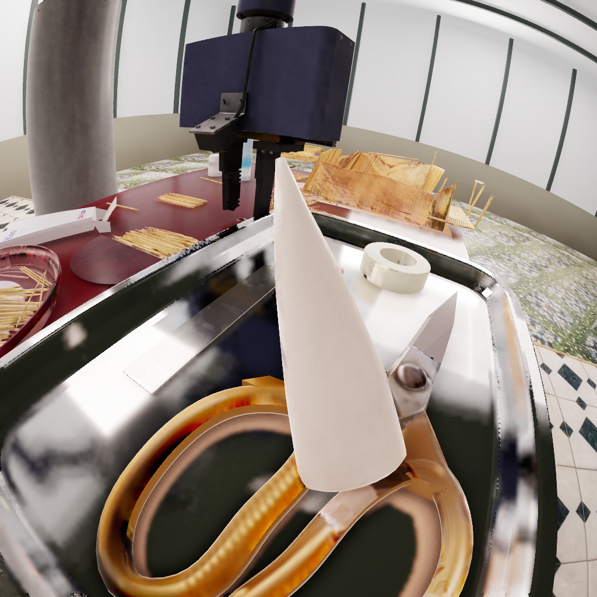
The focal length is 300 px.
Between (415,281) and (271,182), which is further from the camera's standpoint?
(271,182)

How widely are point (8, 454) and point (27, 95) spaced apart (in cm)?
53.1

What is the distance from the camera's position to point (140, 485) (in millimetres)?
67

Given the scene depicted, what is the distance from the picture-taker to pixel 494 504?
0.07m

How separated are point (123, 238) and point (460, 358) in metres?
0.25

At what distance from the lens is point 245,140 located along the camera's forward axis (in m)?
0.25

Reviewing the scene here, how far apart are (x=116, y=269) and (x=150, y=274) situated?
0.170 feet

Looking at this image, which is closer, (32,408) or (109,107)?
(32,408)

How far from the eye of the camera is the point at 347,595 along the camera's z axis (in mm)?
53

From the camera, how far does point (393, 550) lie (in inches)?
2.58

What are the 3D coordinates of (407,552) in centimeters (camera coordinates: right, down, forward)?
(3.3, 7.8, 6.4)

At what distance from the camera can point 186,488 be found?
3.00 inches

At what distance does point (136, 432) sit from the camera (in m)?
0.09

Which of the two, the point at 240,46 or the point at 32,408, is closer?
the point at 32,408

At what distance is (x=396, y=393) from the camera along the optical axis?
0.11 metres

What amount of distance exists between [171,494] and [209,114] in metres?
0.26

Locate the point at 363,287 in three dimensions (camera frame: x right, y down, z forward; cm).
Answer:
(4.2, -0.7, 19.1)
